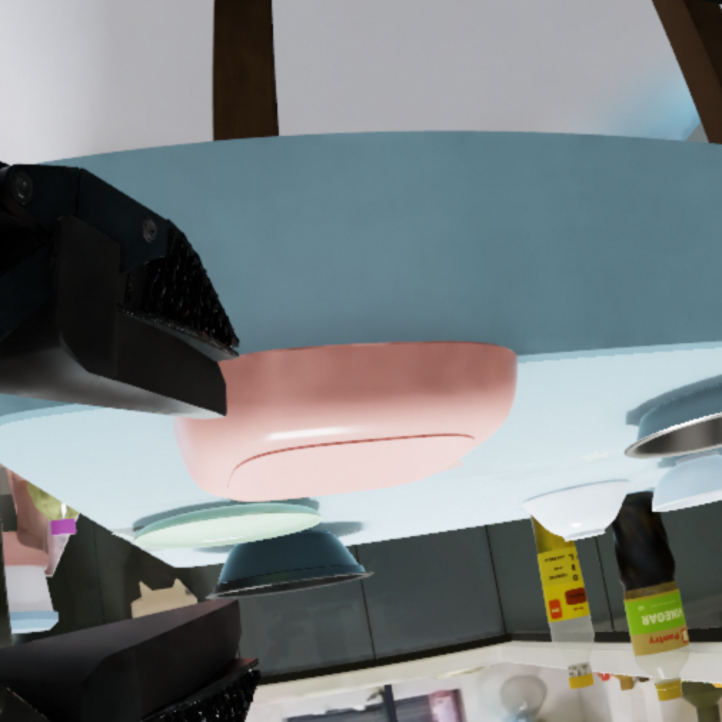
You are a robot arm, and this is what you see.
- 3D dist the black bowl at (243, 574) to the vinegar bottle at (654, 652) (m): 0.456
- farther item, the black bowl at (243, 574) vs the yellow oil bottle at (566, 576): yellow oil bottle
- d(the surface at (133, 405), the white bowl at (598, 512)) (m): 0.576
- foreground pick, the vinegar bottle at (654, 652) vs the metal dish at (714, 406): metal dish
